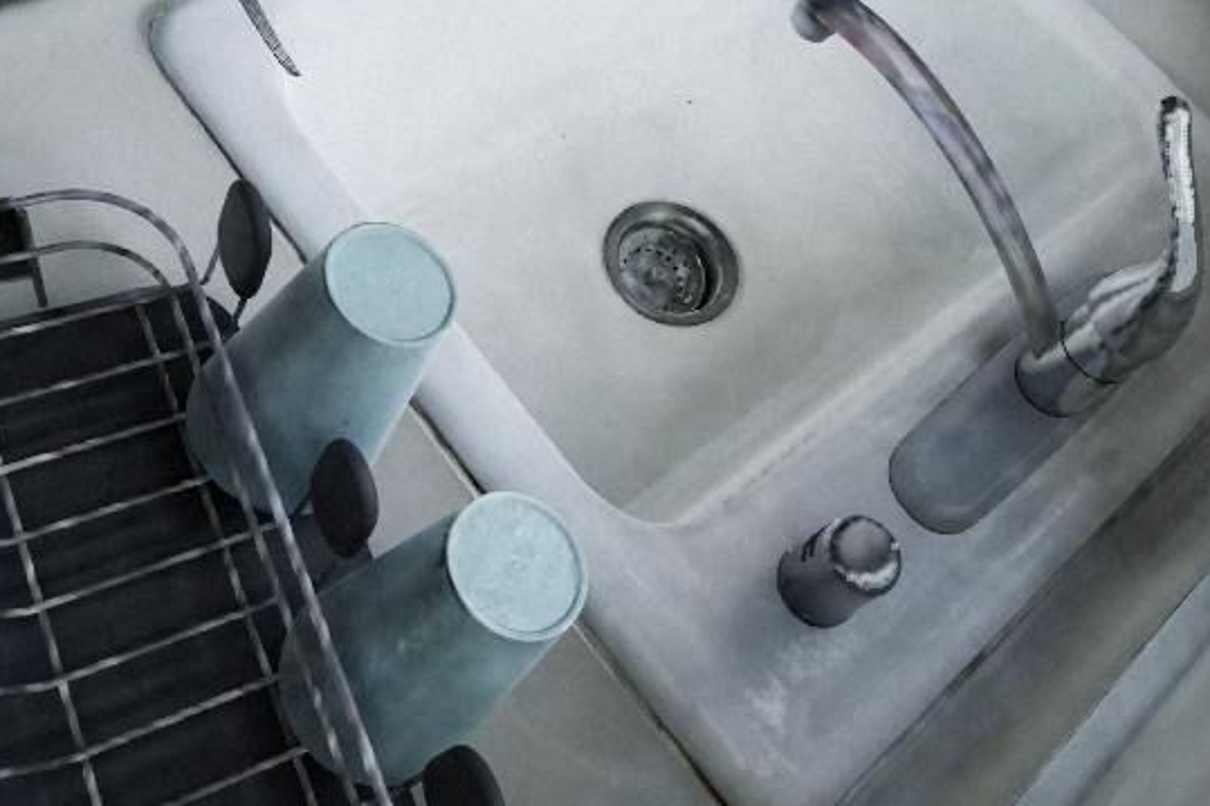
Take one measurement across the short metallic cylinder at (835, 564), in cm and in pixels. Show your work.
Actual size ≈ 4.2 cm
Edges: (816, 532), (861, 608)
Size in pixels = sqrt((861 - 816)^2 + (608 - 532)^2) = 88 px
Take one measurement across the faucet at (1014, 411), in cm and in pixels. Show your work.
Actual size ≈ 14.1 cm
Edges: (905, 511), (1099, 334)
Size in pixels = sqrt((1099 - 905)^2 + (511 - 334)^2) = 263 px
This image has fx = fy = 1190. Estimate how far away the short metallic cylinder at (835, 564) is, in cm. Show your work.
Depth = focal length * actual size / size in pixels = 1190 * 4.2 / 88 = 56.8 cm
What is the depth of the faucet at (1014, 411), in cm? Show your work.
Depth = focal length * actual size / size in pixels = 1190 * 14.1 / 263 = 63.8 cm
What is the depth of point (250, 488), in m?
0.501
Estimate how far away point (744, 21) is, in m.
1.056
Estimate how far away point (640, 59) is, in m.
1.006
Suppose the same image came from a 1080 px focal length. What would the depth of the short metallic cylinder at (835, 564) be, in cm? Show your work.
Depth = focal length * actual size / size in pixels = 1080 * 4.2 / 88 = 51.5 cm
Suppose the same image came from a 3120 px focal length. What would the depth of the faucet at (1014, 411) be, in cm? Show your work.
Depth = focal length * actual size / size in pixels = 3120 * 14.1 / 263 = 167.3 cm
